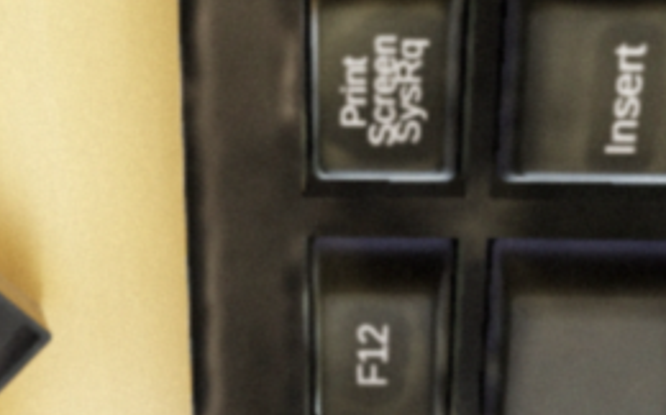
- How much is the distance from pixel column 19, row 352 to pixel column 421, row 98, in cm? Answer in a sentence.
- The Euclidean distance from pixel column 19, row 352 to pixel column 421, row 98 measures 5.4 centimeters.
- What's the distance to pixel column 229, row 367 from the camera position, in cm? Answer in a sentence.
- Pixel column 229, row 367 appears at a camera distance of 9.6 centimeters.
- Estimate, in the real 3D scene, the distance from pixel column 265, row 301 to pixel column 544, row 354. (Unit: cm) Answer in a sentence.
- Going straight from pixel column 265, row 301 to pixel column 544, row 354 covers 2.4 centimeters.
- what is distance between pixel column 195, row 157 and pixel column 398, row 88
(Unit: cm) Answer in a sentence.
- The segment joining pixel column 195, row 157 and pixel column 398, row 88 has a length of 1.8 centimeters.
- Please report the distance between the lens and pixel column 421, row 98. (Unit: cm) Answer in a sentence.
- From the look of it, pixel column 421, row 98 is 8.3 centimeters from the camera.
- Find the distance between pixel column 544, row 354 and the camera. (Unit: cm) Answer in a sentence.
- Pixel column 544, row 354 appears at a camera distance of 9.0 centimeters.
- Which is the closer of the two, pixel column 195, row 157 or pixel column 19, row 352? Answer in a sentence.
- Of pixel column 195, row 157 and pixel column 19, row 352, the one in front from the camera's view is pixel column 195, row 157.
